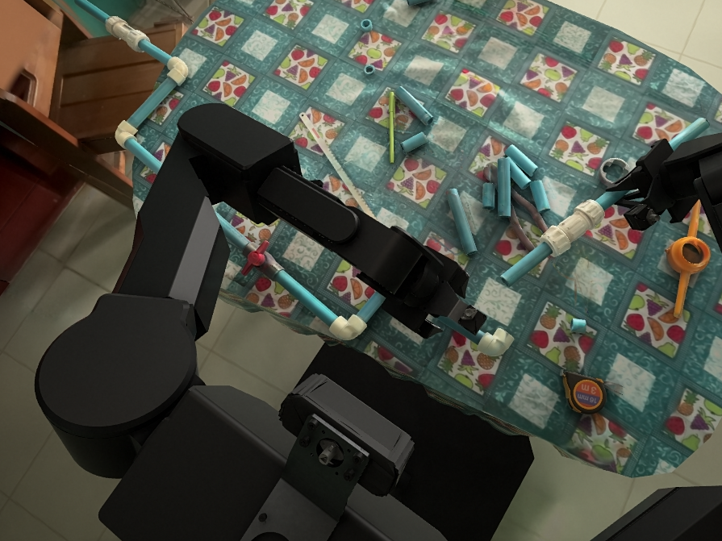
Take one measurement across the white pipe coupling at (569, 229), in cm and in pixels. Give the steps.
True span ≈ 10.0 cm
Opposite edges: (549, 246), (600, 205)
Span in the image = √((600 - 549)² + (246 - 205)²) = 65 px
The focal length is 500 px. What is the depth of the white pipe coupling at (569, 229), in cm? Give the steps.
Distance from the camera = focal length × true span / span in the image = 500 × 10.0 / 65 = 76.9 cm
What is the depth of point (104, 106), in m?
1.53
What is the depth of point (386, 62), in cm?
98.6
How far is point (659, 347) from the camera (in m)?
0.79
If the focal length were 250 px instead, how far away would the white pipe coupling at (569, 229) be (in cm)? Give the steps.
Distance from the camera = focal length × true span / span in the image = 250 × 10.0 / 65 = 38.5 cm
